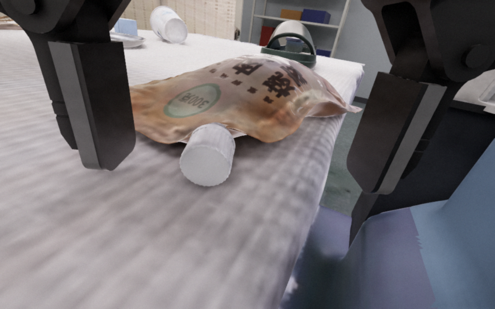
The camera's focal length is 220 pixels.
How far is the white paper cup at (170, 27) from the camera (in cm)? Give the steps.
Real size ≈ 10.5 cm
Edge pixels: (153, 10), (183, 41)
Apparent size = √((183 - 153)² + (41 - 10)²) = 43 px
Distance from the camera = focal length × real size / apparent size = 220 × 10.5 / 43 = 53.7 cm
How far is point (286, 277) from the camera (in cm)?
6.7
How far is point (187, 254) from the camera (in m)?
0.060
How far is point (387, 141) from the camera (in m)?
0.068
